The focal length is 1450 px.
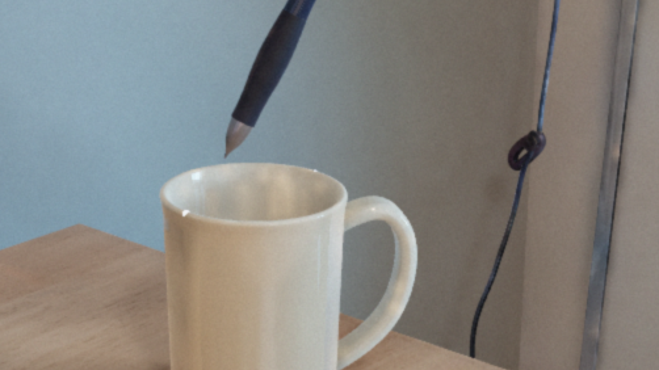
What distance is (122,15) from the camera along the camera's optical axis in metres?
1.001

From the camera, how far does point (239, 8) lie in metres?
1.093

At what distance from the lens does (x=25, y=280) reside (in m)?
0.765

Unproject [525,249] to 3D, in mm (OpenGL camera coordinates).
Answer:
(205, -68, -1513)

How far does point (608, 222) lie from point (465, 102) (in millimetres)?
187

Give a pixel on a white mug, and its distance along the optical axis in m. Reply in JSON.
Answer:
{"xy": [231, 305], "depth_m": 0.580}

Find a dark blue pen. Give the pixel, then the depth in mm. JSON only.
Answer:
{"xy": [276, 50], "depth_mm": 572}

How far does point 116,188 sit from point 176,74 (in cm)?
9.6

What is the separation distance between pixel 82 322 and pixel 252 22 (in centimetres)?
44.2

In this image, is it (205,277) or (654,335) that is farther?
(654,335)

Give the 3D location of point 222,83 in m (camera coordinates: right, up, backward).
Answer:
(-0.081, 0.077, -1.095)

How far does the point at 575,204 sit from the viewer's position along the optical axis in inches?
57.51

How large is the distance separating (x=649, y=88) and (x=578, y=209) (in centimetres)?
16.2

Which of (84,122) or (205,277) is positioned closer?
(205,277)

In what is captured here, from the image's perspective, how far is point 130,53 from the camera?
3.328ft

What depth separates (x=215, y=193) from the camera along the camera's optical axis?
2.086 ft

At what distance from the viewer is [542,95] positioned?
4.299 feet

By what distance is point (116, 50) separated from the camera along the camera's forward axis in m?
1.003

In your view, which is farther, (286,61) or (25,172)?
(25,172)
